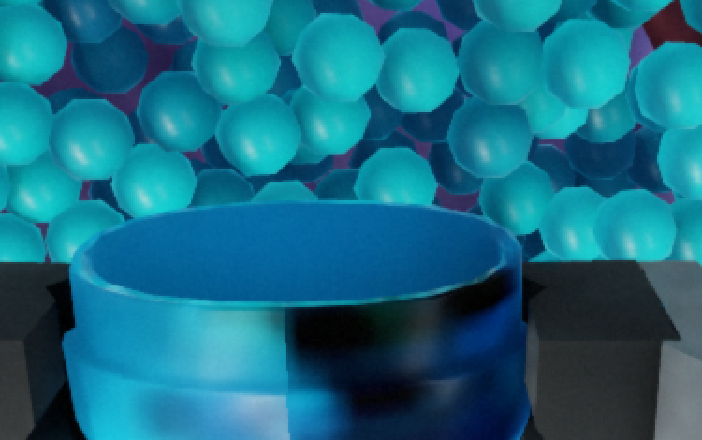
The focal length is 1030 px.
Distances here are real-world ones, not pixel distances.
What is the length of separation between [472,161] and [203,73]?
1.31 inches

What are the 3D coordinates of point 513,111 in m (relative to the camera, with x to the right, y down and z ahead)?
(0.019, -0.013, 0.121)

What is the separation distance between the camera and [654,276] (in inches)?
3.08

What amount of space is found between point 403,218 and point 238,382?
0.067ft

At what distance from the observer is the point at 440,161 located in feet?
0.484

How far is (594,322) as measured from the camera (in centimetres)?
7.1

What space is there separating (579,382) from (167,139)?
7.3 cm

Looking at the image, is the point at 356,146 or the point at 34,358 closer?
the point at 34,358

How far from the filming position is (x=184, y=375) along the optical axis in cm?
7.4

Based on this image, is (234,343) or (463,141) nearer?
(234,343)

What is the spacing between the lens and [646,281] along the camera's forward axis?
0.077 m

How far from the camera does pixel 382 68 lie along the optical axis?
0.392 feet

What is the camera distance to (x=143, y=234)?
85 millimetres

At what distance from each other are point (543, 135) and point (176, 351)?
74mm

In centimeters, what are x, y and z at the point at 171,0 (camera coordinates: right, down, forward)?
(-2.0, -2.5, 11.6)

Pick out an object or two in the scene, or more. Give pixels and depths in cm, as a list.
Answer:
- blue cap [298, 356]: 7.2 cm

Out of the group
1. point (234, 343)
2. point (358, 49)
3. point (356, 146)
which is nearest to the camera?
point (234, 343)

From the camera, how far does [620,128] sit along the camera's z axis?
0.135 meters
